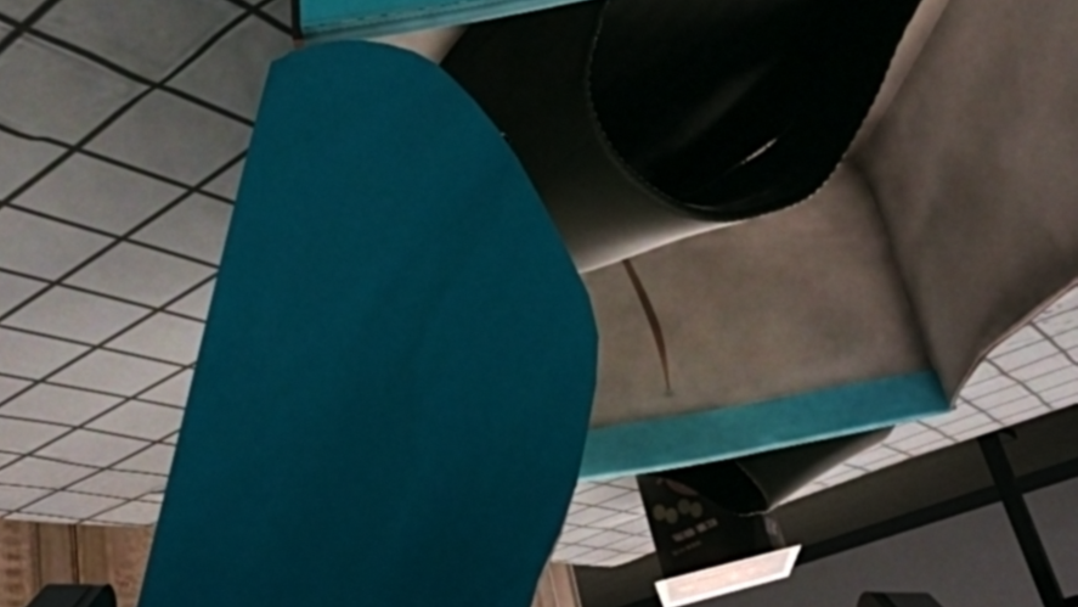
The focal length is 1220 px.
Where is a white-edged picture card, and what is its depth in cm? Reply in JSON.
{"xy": [726, 579], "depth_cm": 80.4}
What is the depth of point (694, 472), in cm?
75.8
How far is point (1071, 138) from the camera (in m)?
0.329
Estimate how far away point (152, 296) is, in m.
0.452
